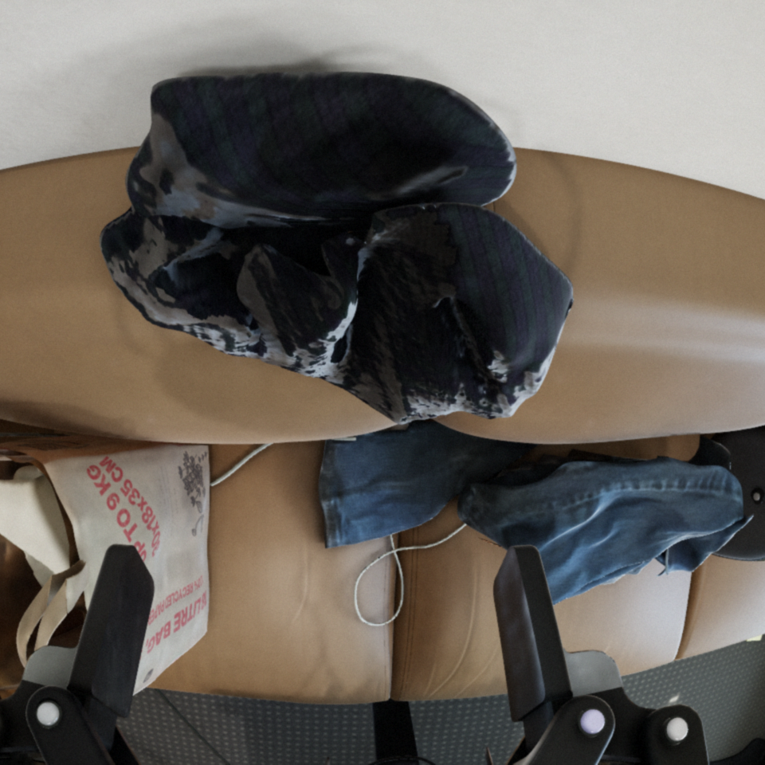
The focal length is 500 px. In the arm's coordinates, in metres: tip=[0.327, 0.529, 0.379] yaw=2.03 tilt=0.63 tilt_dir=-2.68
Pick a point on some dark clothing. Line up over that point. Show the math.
Dark clothing: at (236, 217)
Going straight down, the gripper lands at: (337, 414)
Error right in the image ≈ -0.046 m
Error up in the image ≈ 0.113 m
Image right, in the arm's axes = (cos(yaw), sin(yaw)) = (cos(2.03), sin(2.03)) = (-0.443, 0.896)
Image up, in the arm's axes = (-sin(yaw), cos(yaw)) = (-0.896, -0.443)
Move = error right × image right + error up × image up = -0.046 × (-0.443, 0.896) + 0.113 × (-0.896, -0.443) = (-0.081, -0.091) m
Target = tip + move = (0.327, 0.529) + (-0.081, -0.091) = (0.246, 0.438) m
Distance to move = √((-0.081)² + (-0.091)²) = 0.122 m
Lined up before the move (within 0.02 m)? 0.122 ≥ 0.02, so no
